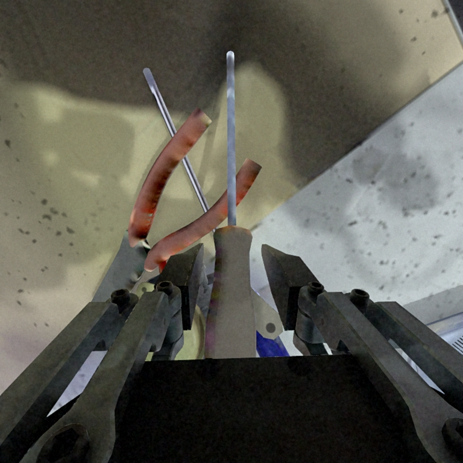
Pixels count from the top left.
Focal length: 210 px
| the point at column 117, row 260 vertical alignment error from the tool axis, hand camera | down by 3 cm |
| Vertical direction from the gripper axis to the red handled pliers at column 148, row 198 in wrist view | up |
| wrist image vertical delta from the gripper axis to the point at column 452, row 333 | down by 11 cm |
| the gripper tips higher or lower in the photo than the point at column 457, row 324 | higher |
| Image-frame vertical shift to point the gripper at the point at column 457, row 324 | down |
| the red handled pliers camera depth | 16 cm |
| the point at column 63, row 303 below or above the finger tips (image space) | below |
